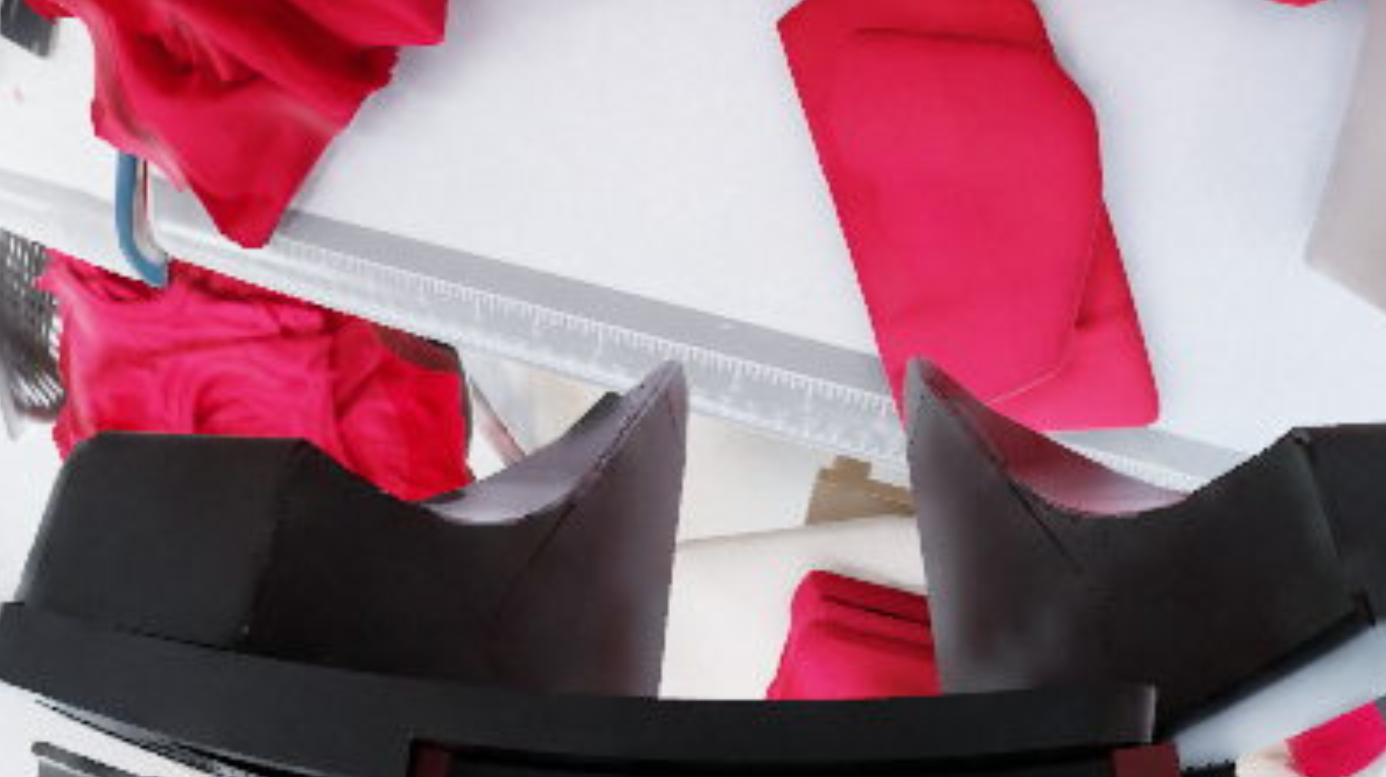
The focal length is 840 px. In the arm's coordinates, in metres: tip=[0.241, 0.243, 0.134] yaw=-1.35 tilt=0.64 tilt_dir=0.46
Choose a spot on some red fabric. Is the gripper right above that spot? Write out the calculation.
Red fabric: at (967, 134)
Going straight down, the gripper lands at: (861, 234)
Offset right in the image: about 0.031 m
Offset up in the image: about 0.032 m
Image right, in the arm's axes = (cos(yaw), sin(yaw)) = (cos(-1.35), sin(-1.35)) = (0.219, -0.976)
Image up, in the arm's axes = (-sin(yaw), cos(yaw)) = (0.976, 0.219)
Move = offset right * image right + offset up * image up = 0.031 * (0.219, -0.976) + 0.032 * (0.976, 0.219) = (0.038, -0.023) m
New position = tip + move = (0.241, 0.243) + (0.038, -0.023) = (0.279, 0.220) m
Distance to move = sqrt(0.038^2 + (-0.023)^2) = 0.044 m
Lined up (within 0.02 m)? 0.044 >= 0.02, so no
